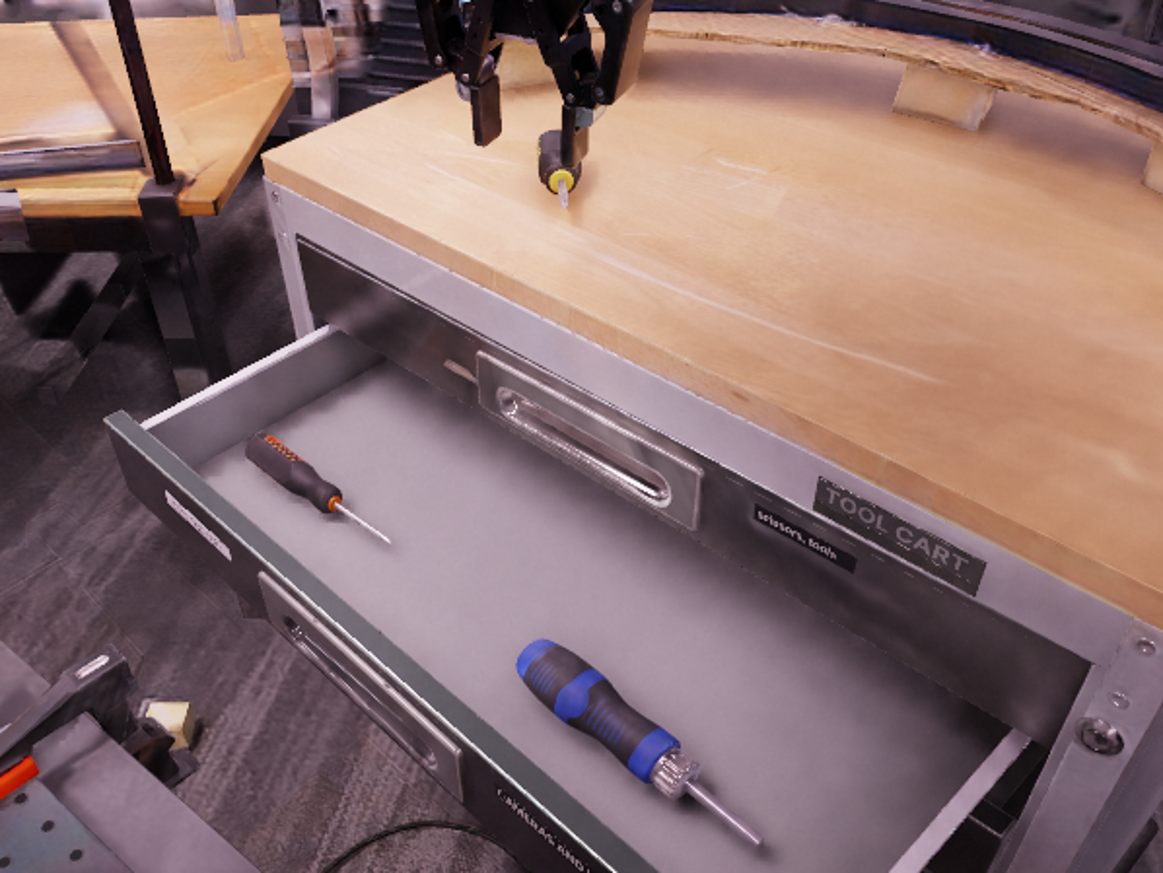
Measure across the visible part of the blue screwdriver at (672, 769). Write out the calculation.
Physical size ≈ 17.8 cm
Edge pixels: (523, 650), (762, 841)
Size in pixels = √((762 - 523)² + (841 - 650)²) = 306 px
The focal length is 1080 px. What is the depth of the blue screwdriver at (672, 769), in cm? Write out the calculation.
Distance from the camera = focal length × physical size / size in pixels = 1080 × 17.8 / 306 = 62.8 cm
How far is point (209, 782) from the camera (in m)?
1.468
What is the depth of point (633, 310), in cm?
66.1
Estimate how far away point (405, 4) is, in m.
1.262
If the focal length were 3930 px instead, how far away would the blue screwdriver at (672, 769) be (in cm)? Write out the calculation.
Distance from the camera = focal length × physical size / size in pixels = 3930 × 17.8 / 306 = 228.6 cm
